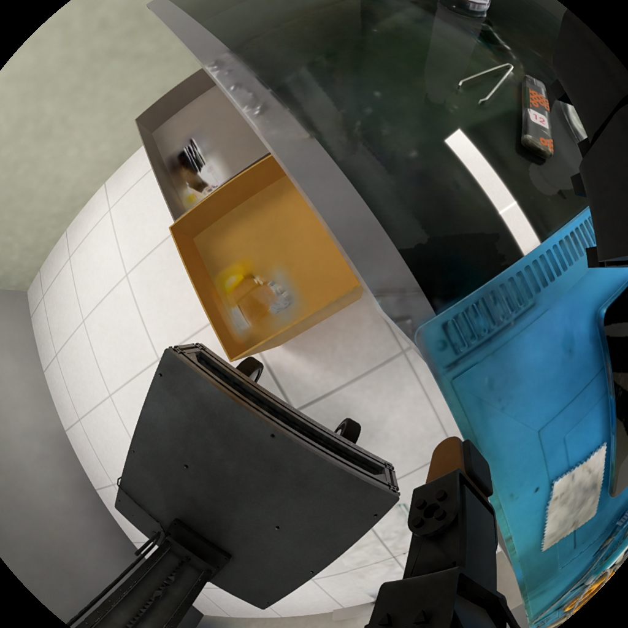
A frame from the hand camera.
1. Could you estimate how far the metal tweezers at (x=485, y=72) is from the camera?
4.3 inches.
2. Could you estimate how far point (x=483, y=527) is from the camera?
2.4 inches.
3. Could you estimate how far the greyish-white cleaning cloth at (x=572, y=481) is from the camera?
3.7 inches.
4. Could you estimate how far point (x=198, y=451) is from the camera?
18.4 inches.
5. Could you estimate how far point (x=216, y=421) is from the camera?
18.2 inches.
6. Could you estimate how far point (x=500, y=306) is from the camera?
4.4 inches.
7. Point (x=590, y=220) is how far from the camera?
4.0 inches.
